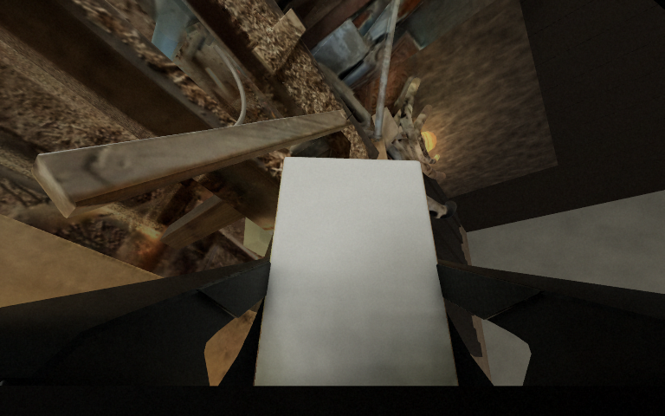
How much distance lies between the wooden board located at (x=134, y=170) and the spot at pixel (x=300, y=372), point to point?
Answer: 14.3cm.
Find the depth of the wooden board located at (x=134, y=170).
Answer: 13.8cm.
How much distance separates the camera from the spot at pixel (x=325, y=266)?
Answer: 7.2cm.
